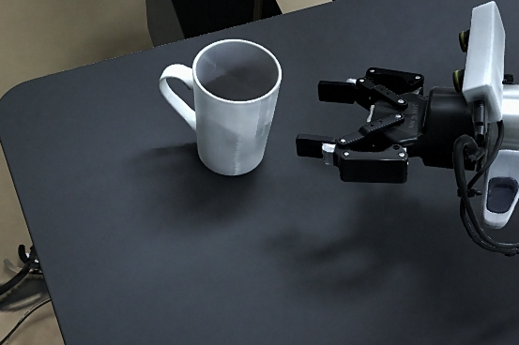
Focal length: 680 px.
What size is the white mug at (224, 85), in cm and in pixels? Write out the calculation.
Actual size ~ 12.3 cm
Endpoints: (202, 49), (263, 150)
Size in the image = sqrt((263 - 202)**2 + (150 - 49)**2) = 118 px
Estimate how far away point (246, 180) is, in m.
0.72
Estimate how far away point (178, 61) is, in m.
0.82
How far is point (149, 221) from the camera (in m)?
0.68
